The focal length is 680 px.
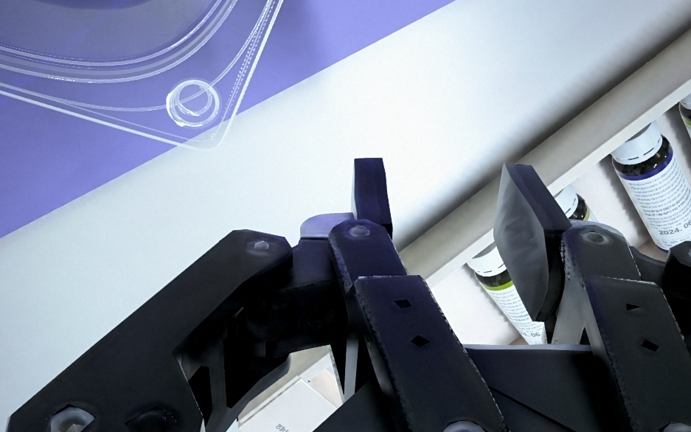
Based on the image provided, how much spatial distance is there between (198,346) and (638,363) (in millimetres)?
62

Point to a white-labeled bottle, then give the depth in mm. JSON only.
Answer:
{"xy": [658, 200], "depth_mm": 291}

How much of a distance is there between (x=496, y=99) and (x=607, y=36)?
5.2 cm

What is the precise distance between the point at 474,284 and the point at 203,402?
8.83 inches

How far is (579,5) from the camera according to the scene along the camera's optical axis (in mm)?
266

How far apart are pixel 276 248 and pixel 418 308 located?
0.03m

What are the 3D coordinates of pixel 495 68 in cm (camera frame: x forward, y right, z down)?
(26.9, 6.0, -5.9)

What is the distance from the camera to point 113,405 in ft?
0.28

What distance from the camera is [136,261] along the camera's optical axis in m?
0.27

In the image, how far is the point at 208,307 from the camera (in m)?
0.10

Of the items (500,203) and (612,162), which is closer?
(500,203)

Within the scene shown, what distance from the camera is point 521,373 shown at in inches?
3.87

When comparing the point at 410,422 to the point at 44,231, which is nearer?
the point at 410,422

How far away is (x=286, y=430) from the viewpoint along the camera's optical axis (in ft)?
0.97

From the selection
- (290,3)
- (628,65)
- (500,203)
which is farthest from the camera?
(628,65)

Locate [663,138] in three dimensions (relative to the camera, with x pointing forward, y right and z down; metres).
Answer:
(0.284, 0.134, -0.033)

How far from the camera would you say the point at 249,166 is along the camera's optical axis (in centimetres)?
26.2

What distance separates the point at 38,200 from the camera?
244 mm
